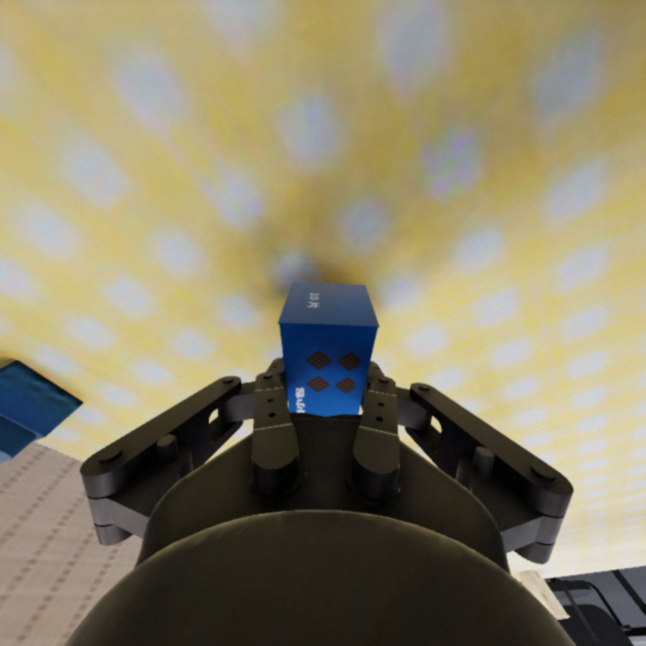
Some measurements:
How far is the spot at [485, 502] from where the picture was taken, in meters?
0.060 meters
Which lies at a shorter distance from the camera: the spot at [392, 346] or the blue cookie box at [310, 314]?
the blue cookie box at [310, 314]
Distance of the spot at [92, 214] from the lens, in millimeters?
134 millimeters
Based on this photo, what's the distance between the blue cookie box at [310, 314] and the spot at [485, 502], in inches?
3.4 inches
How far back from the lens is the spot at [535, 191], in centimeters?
12.9 centimeters
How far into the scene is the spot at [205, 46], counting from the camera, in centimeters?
9.9 centimeters
